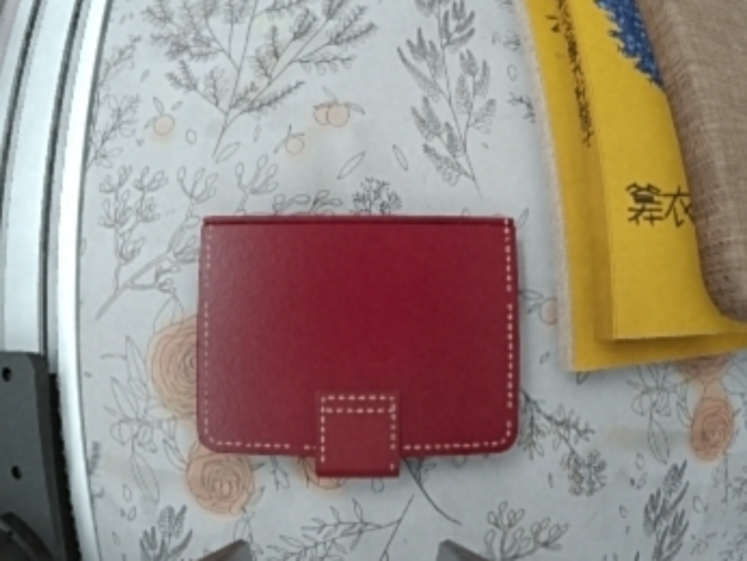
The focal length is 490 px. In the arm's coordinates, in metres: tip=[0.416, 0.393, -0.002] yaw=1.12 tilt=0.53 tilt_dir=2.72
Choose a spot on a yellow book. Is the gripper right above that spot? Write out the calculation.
Yellow book: at (540, 52)
Spot straight below the gripper: (347, 493)
Error right in the image: about 0.075 m
Error up in the image: about 0.164 m
Image right, in the arm's axes = (cos(yaw), sin(yaw)) = (cos(1.12), sin(1.12)) = (0.436, 0.900)
Image up, in the arm's axes = (-sin(yaw), cos(yaw)) = (-0.900, 0.436)
Move = error right * image right + error up * image up = 0.075 * (0.436, 0.900) + 0.164 * (-0.900, 0.436) = (-0.115, 0.139) m
New position = tip + move = (0.416, 0.393) + (-0.115, 0.139) = (0.301, 0.532) m
Distance to move = sqrt((-0.115)^2 + 0.139^2) = 0.180 m
Lined up (within 0.02 m)? 0.180 >= 0.02, so no
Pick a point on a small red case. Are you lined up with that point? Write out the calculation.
Small red case: at (387, 341)
Spot straight below the gripper: (347, 493)
Error right in the image: about 0.013 m
Error up in the image: about 0.055 m
Image right, in the arm's axes = (cos(yaw), sin(yaw)) = (cos(1.12), sin(1.12)) = (0.436, 0.900)
Image up, in the arm's axes = (-sin(yaw), cos(yaw)) = (-0.900, 0.436)
Move = error right * image right + error up * image up = 0.013 * (0.436, 0.900) + 0.055 * (-0.900, 0.436) = (-0.044, 0.036) m
New position = tip + move = (0.416, 0.393) + (-0.044, 0.036) = (0.372, 0.429) m
Distance to move = sqrt((-0.044)^2 + 0.036^2) = 0.057 m
Lined up (within 0.02 m)? 0.057 >= 0.02, so no
